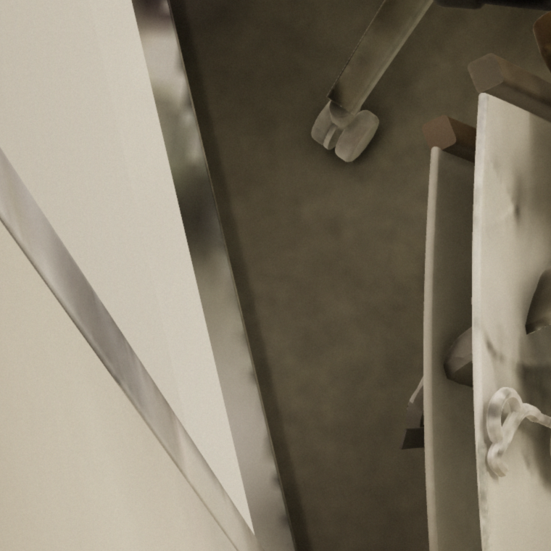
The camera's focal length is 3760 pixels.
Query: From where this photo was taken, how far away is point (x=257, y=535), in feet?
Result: 12.2ft
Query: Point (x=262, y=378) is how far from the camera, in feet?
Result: 12.5ft
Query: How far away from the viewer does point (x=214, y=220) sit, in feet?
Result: 12.5ft
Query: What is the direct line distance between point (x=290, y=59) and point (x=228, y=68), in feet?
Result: 0.2ft
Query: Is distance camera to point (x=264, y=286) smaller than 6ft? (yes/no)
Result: No
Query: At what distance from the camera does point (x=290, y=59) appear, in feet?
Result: 12.7ft
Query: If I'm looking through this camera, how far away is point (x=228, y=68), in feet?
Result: 12.7ft
